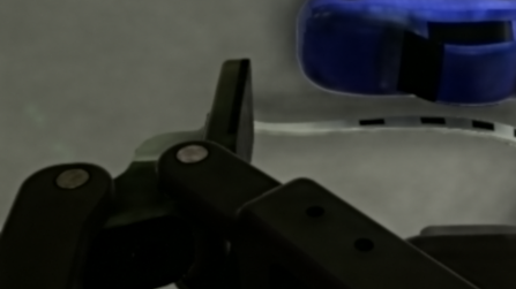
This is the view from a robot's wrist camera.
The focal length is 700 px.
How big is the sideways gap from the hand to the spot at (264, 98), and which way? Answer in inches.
1.7 left
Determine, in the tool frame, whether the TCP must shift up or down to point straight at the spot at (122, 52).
down
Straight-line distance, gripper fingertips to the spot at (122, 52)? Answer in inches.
3.6
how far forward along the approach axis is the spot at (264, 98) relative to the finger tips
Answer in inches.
1.5
